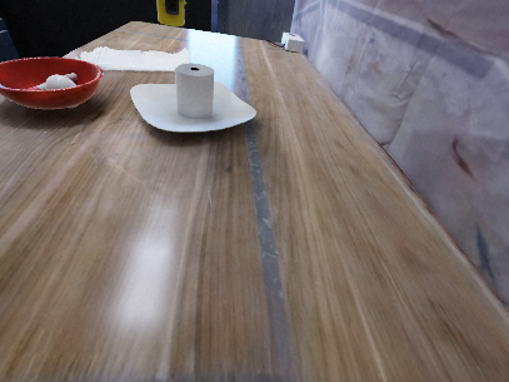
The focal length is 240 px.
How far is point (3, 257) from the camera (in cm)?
22.7
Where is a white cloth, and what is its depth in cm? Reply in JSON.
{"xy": [113, 58], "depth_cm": 64.8}
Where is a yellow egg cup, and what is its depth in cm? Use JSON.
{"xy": [180, 21], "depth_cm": 43.6}
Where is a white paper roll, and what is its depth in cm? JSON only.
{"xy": [193, 88], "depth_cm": 42.9}
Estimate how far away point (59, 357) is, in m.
0.178
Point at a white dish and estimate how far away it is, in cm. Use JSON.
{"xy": [234, 110], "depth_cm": 50.9}
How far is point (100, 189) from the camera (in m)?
0.306
